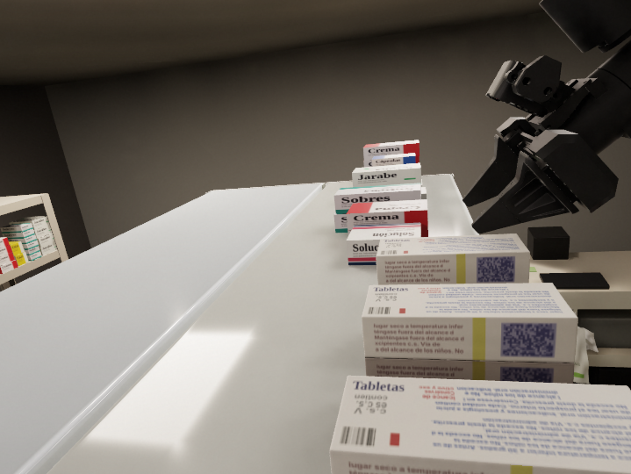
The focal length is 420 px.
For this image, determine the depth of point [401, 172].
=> 78.1 cm
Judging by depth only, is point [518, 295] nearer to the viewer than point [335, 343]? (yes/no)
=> yes
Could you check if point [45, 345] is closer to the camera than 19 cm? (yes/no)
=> no
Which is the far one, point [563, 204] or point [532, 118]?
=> point [532, 118]
